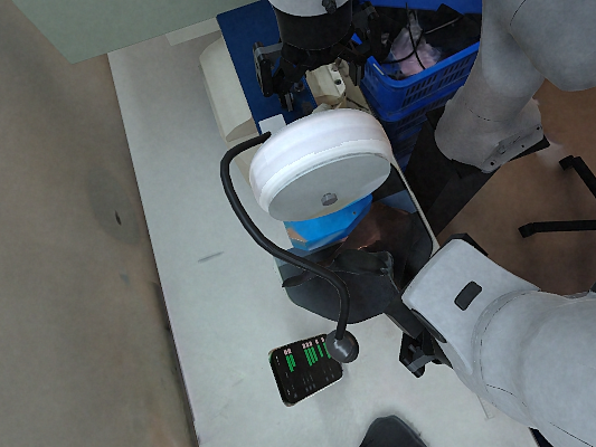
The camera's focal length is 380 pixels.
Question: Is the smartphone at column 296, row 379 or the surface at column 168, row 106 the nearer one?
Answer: the smartphone at column 296, row 379

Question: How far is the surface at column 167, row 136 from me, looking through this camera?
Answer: 873 mm

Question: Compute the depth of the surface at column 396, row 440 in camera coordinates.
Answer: 616 mm

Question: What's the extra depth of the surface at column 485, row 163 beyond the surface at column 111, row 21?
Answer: 221 mm

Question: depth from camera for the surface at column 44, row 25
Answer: 519 mm

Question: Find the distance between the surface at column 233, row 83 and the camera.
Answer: 631 mm

